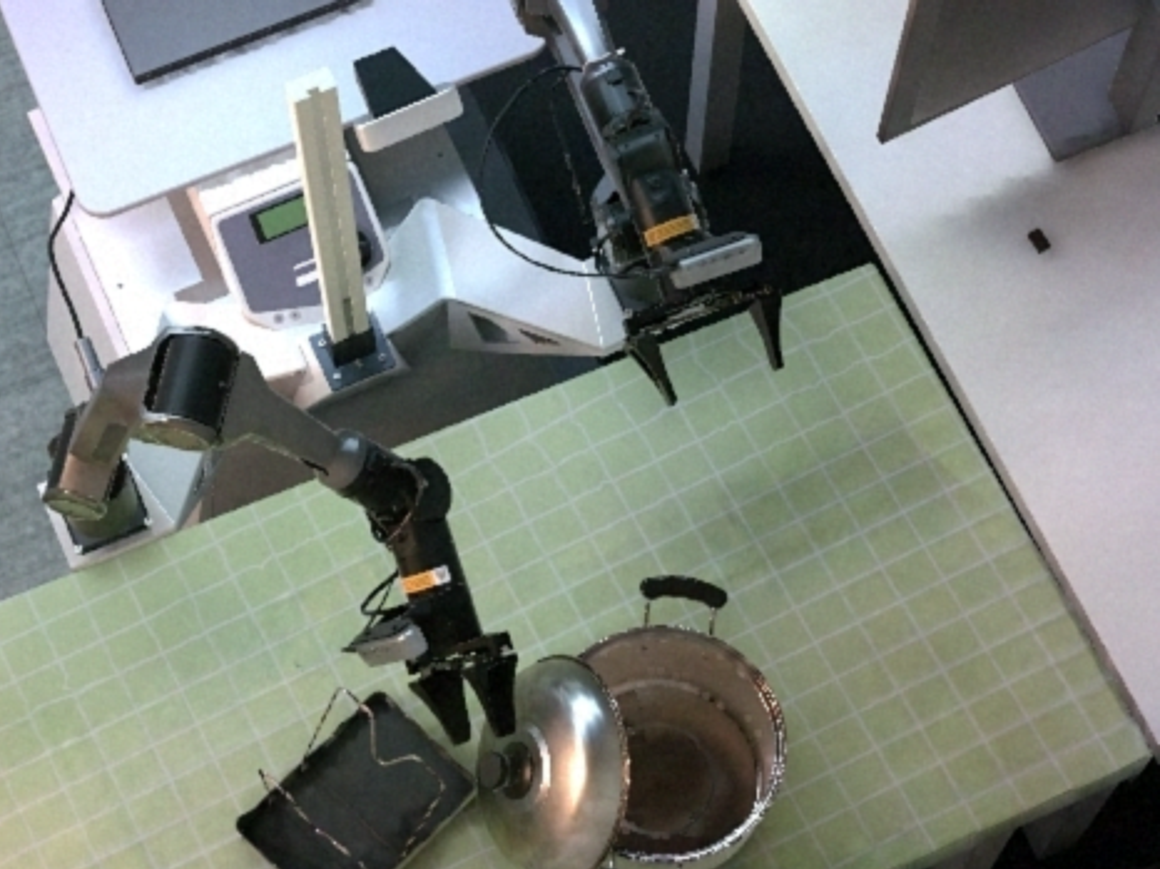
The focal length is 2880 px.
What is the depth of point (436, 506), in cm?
260.1
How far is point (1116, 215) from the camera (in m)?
2.924
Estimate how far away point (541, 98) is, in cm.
385.0
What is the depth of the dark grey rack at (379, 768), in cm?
282.2
